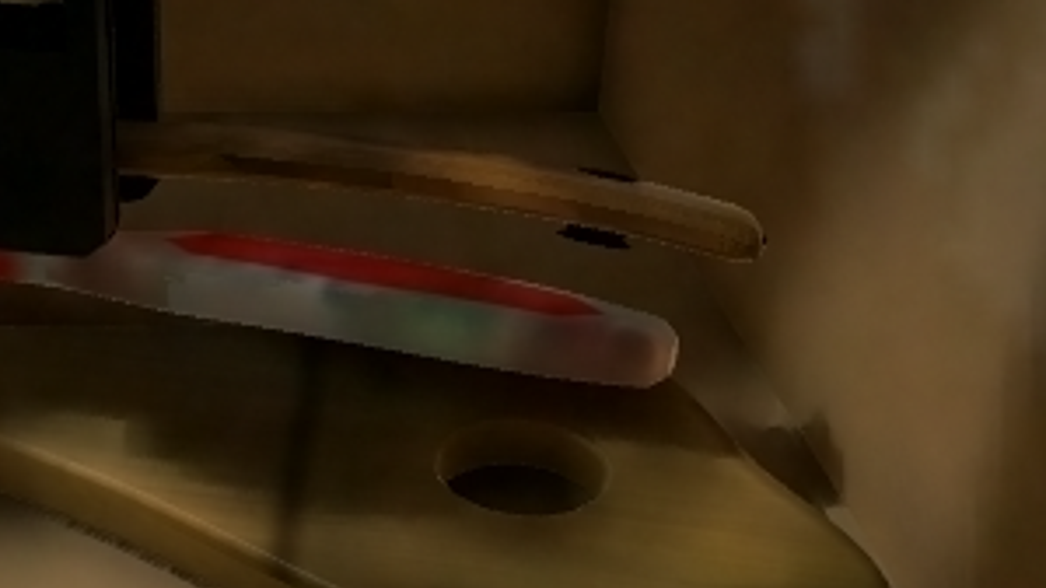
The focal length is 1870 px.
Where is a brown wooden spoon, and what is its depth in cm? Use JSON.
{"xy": [495, 187], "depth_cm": 20.3}
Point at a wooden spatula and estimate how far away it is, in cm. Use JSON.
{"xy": [288, 446], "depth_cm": 21.6}
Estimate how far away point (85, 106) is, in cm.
19.3
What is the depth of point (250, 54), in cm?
30.4
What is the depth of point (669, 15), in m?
0.288
